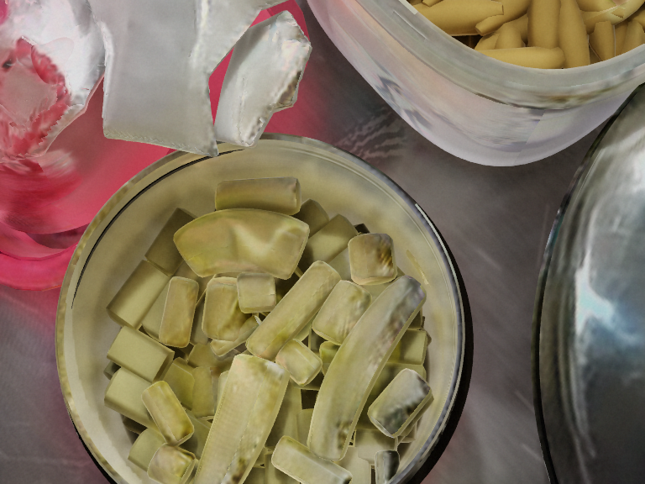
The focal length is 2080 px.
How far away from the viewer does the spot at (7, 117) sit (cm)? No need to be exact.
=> 62 cm.
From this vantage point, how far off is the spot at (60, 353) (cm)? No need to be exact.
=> 62 cm.
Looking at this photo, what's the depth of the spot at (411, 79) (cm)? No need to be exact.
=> 65 cm.
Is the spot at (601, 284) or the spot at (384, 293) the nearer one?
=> The spot at (601, 284).
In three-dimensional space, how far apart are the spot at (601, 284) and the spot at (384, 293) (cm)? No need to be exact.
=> 11 cm.
